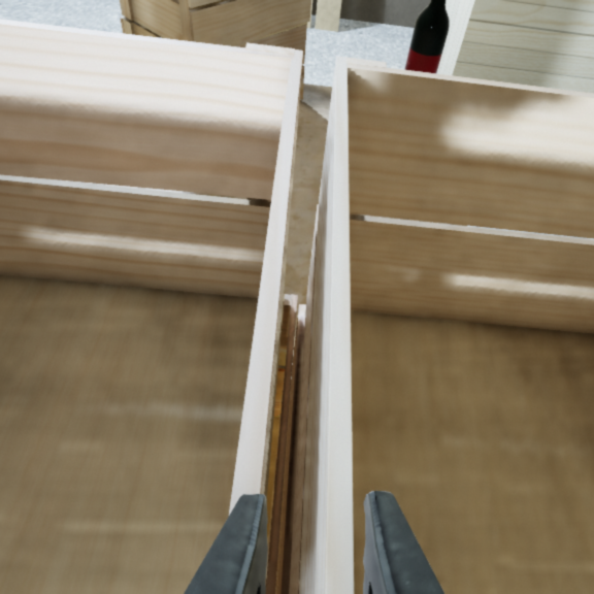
Determine the left-right offset of point (239, 234) from the fingertips.
[A] 6.6 cm left [B] 6.6 cm right
A
Could you estimate how far point (171, 480) is from the fingertips of the gripper?
[A] 41.8 cm [B] 28.8 cm
B
20 cm forward along the gripper axis — would that still leave it short of point (239, 234)?
[A] No [B] Yes
B
